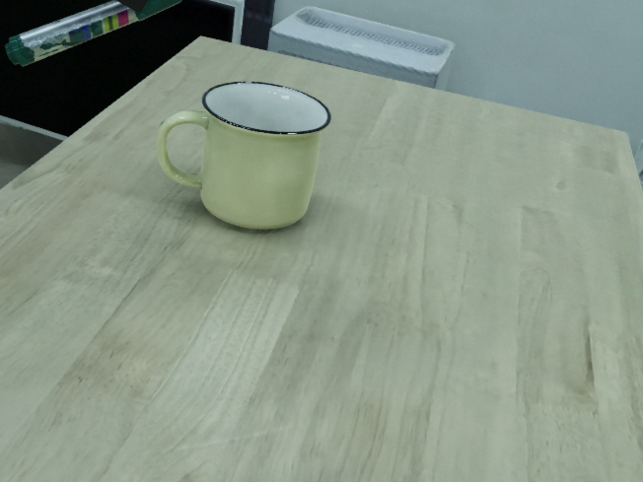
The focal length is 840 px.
At what distance from the camera does the marker pen at <98, 20> appear (mm)? Number only. 550
How far away does the mug at <238, 155> sit from the point where this was shot (mm)? Number only. 602
Can you tell how far the spot at <103, 378> is from the camera (mm)? Number only. 473
